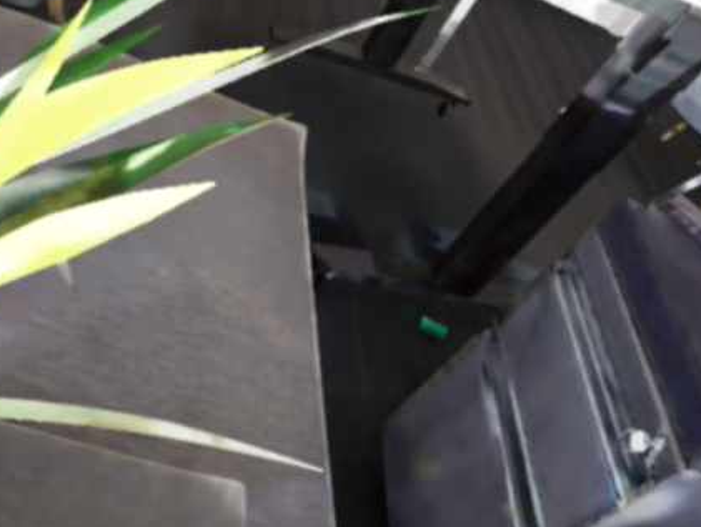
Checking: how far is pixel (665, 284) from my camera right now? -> Around 0.97 meters.
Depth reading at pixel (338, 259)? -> Around 1.59 meters.
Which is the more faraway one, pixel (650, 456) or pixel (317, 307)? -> Pixel (317, 307).
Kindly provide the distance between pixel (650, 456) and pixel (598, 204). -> Around 1.84 meters.
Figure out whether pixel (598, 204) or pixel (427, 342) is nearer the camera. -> Pixel (427, 342).
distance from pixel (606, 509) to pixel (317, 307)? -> Around 0.81 meters.
